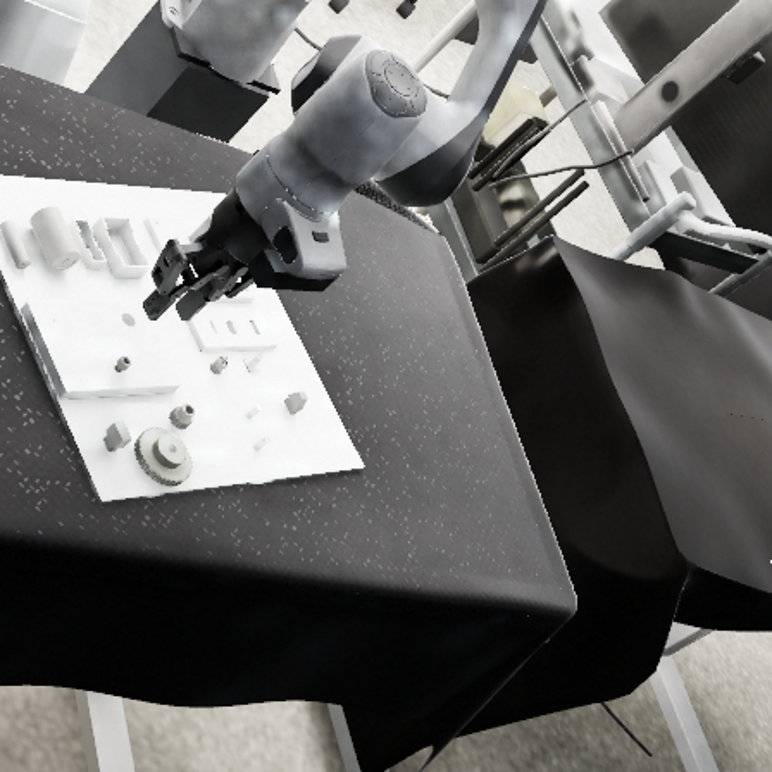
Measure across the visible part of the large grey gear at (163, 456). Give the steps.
Actual size ~ 6.1 cm
Edges: (141, 434), (186, 479)
Apparent size = sqrt((186 - 141)**2 + (479 - 434)**2) = 64 px
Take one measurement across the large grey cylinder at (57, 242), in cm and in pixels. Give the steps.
Actual size ~ 6.7 cm
Edges: (40, 208), (70, 268)
Apparent size = sqrt((70 - 40)**2 + (268 - 208)**2) = 67 px
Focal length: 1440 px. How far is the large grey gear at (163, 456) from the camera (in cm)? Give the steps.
Distance = focal length * actual size / apparent size = 1440 * 6.1 / 64 = 137.2 cm
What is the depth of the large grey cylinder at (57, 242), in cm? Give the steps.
Distance = focal length * actual size / apparent size = 1440 * 6.7 / 67 = 144.0 cm
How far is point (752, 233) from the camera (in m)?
2.349
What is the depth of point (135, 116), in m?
1.722
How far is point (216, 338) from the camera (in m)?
1.563
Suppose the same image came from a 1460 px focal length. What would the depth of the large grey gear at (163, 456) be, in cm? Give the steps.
Distance = focal length * actual size / apparent size = 1460 * 6.1 / 64 = 139.2 cm
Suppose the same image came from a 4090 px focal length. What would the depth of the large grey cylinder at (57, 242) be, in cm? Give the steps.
Distance = focal length * actual size / apparent size = 4090 * 6.7 / 67 = 409.0 cm
